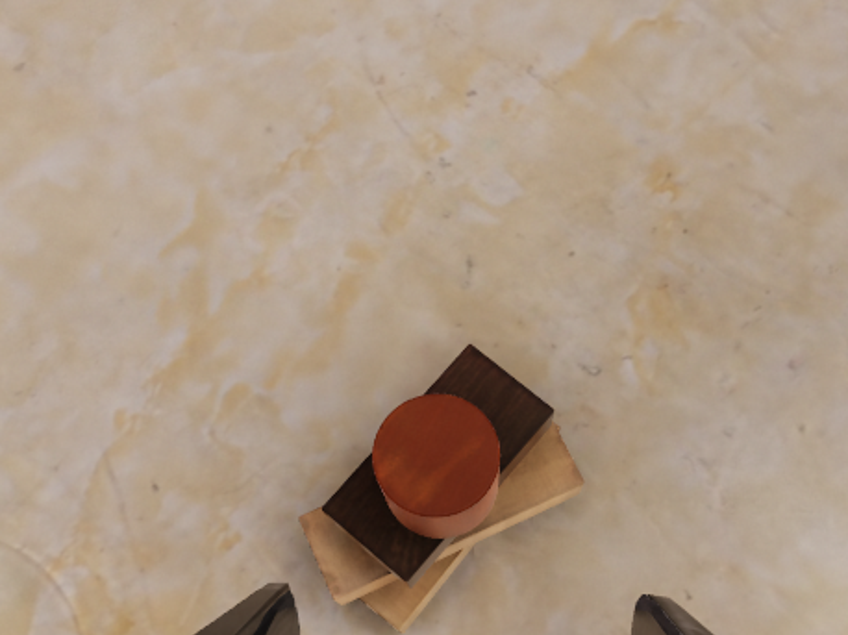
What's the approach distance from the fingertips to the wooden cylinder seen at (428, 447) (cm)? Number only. 6.9
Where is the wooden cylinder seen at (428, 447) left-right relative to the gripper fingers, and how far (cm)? left by 1.1
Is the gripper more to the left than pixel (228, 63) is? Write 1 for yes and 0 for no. 0
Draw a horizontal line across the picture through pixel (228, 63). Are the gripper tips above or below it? below
